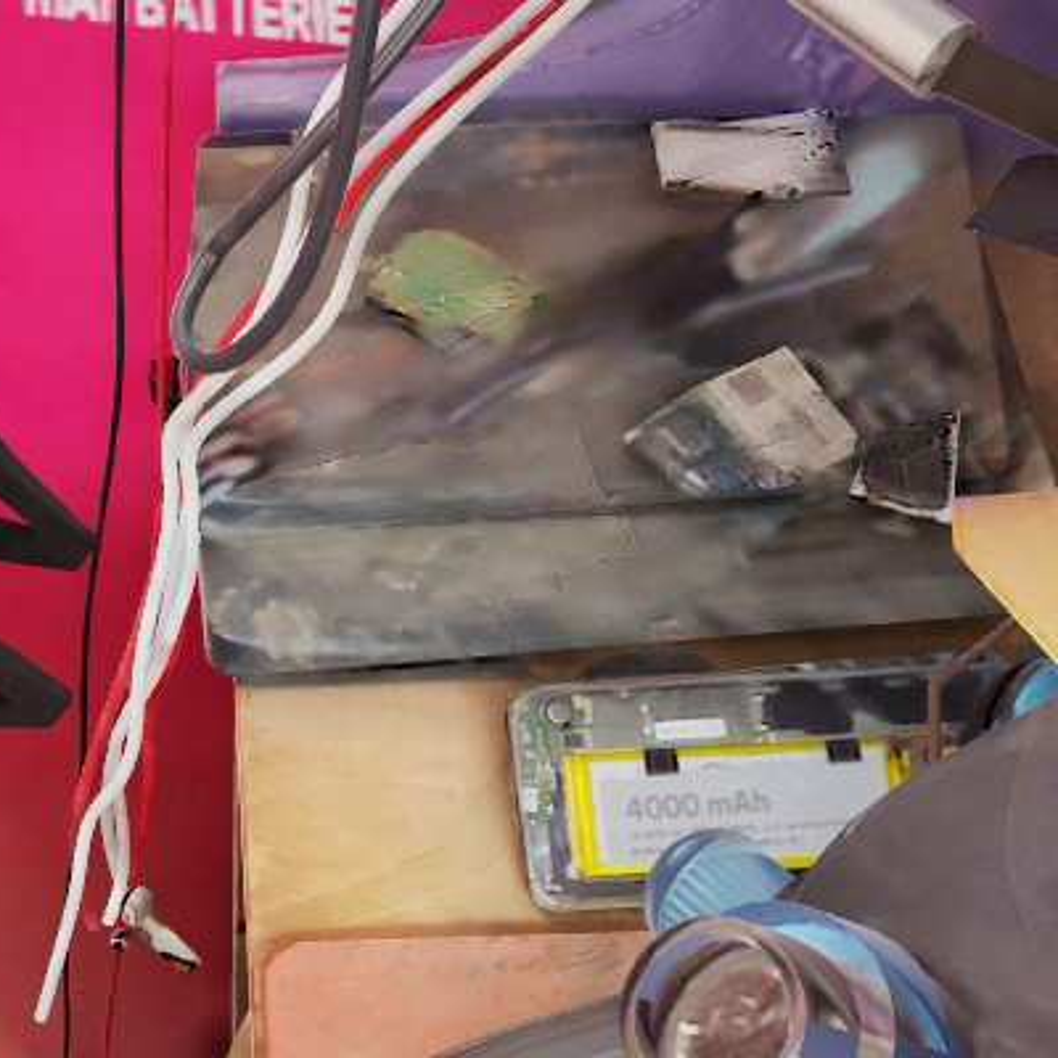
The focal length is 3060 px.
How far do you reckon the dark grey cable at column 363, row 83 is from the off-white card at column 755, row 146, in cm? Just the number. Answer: 38.3
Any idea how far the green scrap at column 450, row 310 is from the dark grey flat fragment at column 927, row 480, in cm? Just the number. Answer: 15.4
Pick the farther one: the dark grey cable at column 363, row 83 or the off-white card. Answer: off-white card
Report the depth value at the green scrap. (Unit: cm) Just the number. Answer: 95.1
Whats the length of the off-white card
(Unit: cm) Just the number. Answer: 6.0
